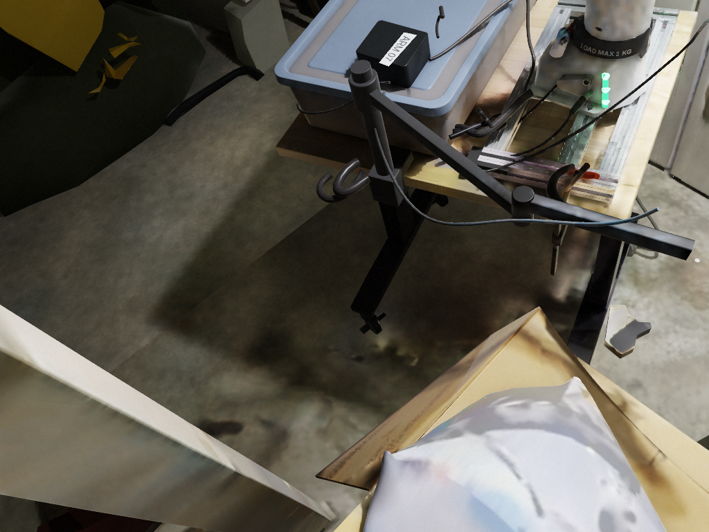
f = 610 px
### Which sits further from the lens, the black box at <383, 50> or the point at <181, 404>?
My answer is the point at <181, 404>.

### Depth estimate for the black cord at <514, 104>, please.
1.14 m.

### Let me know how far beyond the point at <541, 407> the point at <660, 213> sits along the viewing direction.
My estimate is 1.24 m.

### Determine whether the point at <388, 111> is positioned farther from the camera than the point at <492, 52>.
no

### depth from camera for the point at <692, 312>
The depth is 1.80 m.

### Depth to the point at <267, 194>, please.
Roughly 2.42 m.

